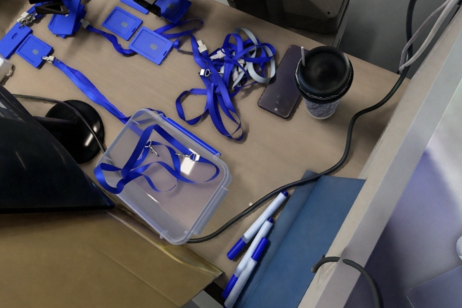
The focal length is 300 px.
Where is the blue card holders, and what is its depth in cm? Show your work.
Pixel: (30, 49)
Edges: (26, 60), (41, 40)
Size in the image = √((41 − 26)² + (60 − 40)²) = 25 px
Real size ≈ 6.9 cm
Distance = focal length × real size ÷ size in the image = 300 × 6.9 ÷ 25 = 82.8 cm
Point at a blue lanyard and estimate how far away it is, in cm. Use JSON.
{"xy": [195, 53], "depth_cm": 72.6}
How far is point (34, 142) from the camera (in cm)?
53.8
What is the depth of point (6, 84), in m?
0.848
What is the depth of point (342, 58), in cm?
45.9
